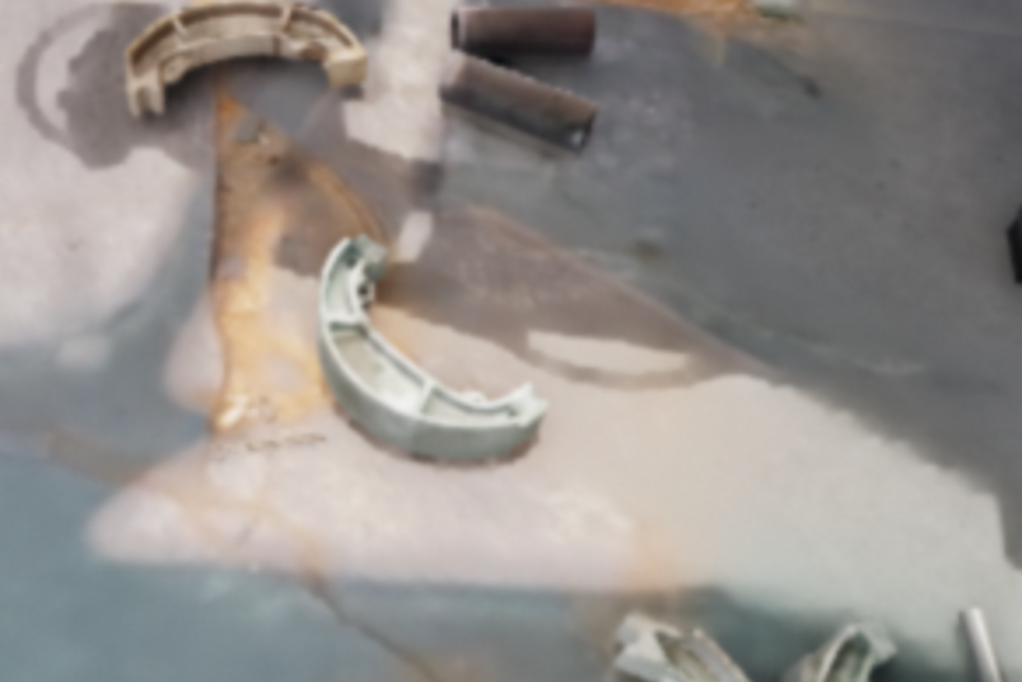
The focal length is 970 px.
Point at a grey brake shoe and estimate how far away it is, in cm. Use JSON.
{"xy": [362, 365], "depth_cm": 41.2}
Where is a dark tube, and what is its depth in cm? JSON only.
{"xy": [467, 26], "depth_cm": 53.2}
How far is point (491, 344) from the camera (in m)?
0.443
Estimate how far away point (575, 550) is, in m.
0.389
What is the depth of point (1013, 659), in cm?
38.1
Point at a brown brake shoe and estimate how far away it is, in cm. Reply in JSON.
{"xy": [250, 26], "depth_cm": 53.0}
